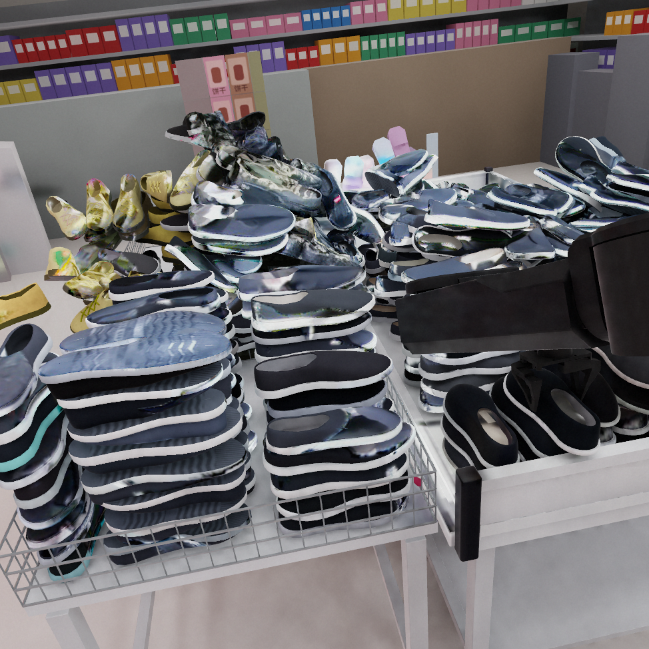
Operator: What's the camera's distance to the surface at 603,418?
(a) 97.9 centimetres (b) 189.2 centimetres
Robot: (a) 97.9 centimetres
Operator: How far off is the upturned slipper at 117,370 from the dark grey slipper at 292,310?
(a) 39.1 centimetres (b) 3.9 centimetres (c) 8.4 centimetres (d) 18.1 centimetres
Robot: (a) 39.1 centimetres
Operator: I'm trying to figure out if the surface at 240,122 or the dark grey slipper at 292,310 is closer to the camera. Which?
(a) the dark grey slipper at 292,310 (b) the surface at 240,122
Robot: (a) the dark grey slipper at 292,310
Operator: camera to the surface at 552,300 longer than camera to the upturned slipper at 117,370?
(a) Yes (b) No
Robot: (b) No
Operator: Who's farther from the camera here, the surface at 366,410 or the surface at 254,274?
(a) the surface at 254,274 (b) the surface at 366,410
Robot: (a) the surface at 254,274
